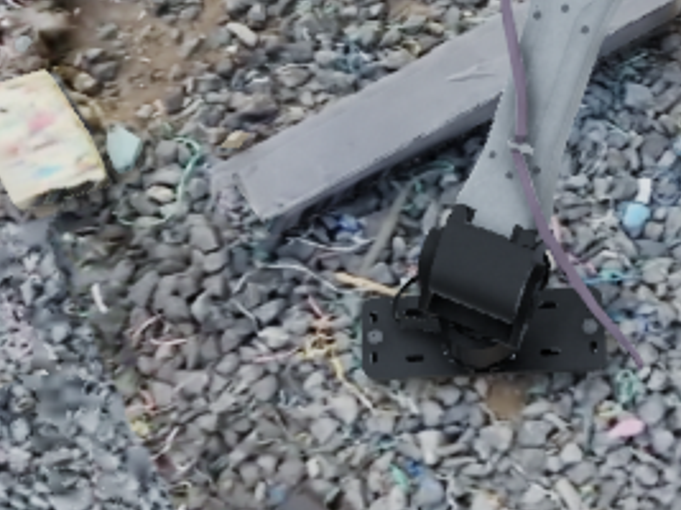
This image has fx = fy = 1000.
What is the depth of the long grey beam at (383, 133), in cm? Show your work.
True size ≈ 6.5 cm
Edges: (365, 99), (401, 165)
Size in the image = √((401 - 365)² + (165 - 99)²) = 75 px
Distance from the camera = focal length × true size / size in the image = 1000 × 6.5 / 75 = 86.7 cm
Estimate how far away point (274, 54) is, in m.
0.955
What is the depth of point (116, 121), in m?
0.959
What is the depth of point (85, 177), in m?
0.921
